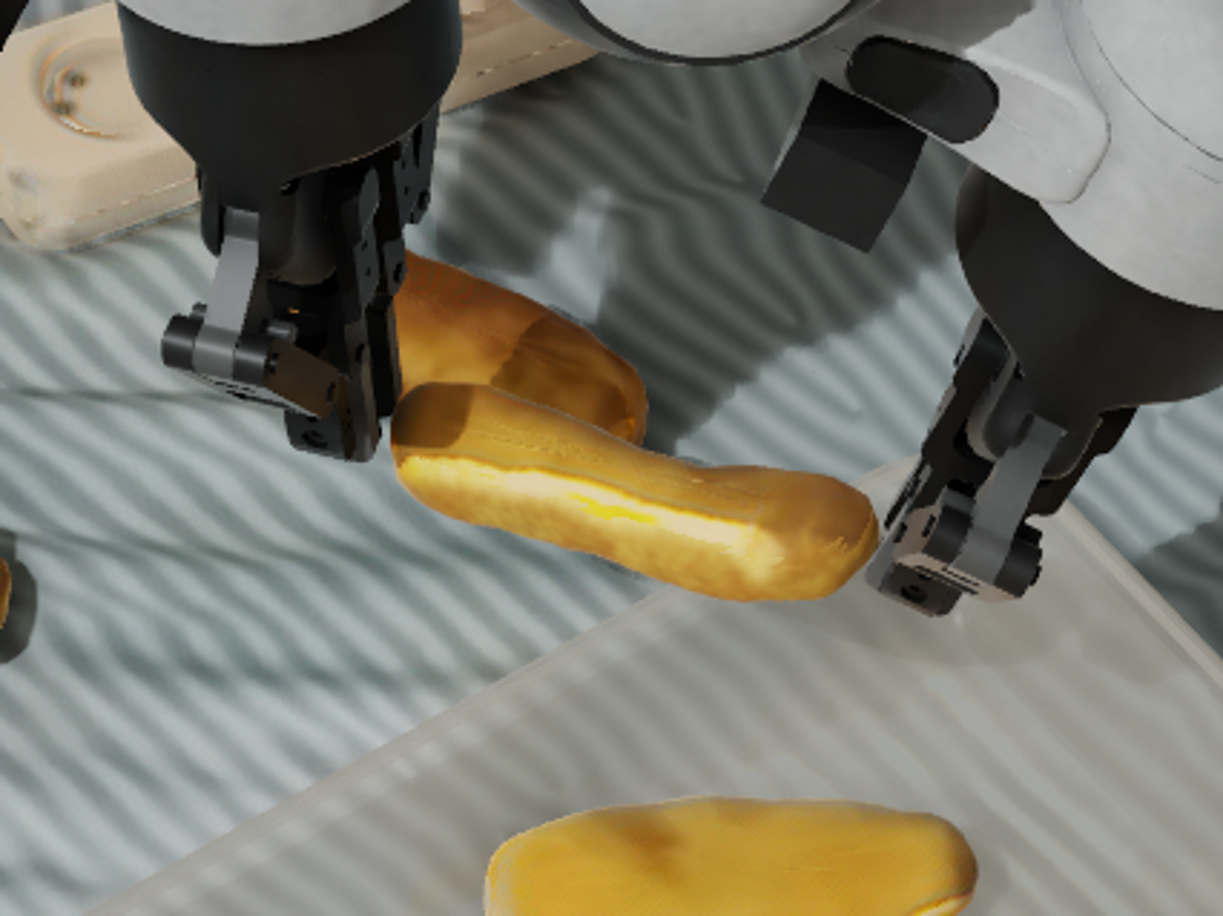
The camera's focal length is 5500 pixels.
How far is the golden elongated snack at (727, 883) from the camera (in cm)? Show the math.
Real span: about 12.1 cm
Opposite edges: (485, 914), (972, 853)
Span in the image = sqrt((972 - 485)^2 + (914 - 853)^2) = 491 px
Distance = focal length * real span / span in the image = 5500 * 12.1 / 491 = 135.5 cm
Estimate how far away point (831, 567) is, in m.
1.29
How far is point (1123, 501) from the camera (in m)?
1.45
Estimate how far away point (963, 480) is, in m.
1.28
